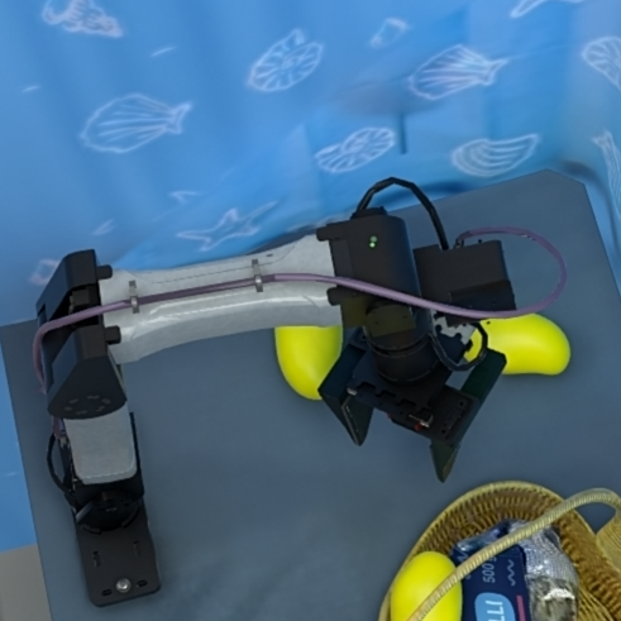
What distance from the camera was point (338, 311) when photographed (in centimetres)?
148.8

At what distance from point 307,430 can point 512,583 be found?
0.27 metres

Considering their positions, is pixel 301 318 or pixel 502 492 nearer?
pixel 301 318

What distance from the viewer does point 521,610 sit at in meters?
1.77

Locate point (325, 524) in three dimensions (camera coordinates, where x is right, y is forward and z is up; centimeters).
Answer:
(1.5, 189.4, -20.9)

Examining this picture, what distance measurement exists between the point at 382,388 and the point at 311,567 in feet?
1.03

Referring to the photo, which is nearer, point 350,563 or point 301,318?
point 301,318

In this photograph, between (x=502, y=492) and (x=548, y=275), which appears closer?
(x=502, y=492)

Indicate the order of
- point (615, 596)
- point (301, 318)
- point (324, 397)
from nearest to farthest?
point (301, 318), point (324, 397), point (615, 596)

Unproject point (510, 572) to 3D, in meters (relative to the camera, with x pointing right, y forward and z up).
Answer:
(0.185, 1.791, -0.242)

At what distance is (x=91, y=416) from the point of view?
5.152 ft

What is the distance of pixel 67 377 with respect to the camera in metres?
1.49

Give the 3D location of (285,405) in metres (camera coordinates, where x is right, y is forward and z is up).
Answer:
(-0.025, 1.947, -0.095)

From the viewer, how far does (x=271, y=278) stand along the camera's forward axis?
1474 millimetres

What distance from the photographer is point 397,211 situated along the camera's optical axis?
202.1 centimetres

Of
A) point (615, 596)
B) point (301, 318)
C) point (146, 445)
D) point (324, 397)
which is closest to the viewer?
point (301, 318)

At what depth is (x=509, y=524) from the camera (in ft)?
6.02

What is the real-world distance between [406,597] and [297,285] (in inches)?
15.82

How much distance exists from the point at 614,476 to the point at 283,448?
0.33 metres

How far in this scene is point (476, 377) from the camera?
1.64m

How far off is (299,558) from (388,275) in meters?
0.49

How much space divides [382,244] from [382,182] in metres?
0.06

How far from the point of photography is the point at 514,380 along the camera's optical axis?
6.350ft
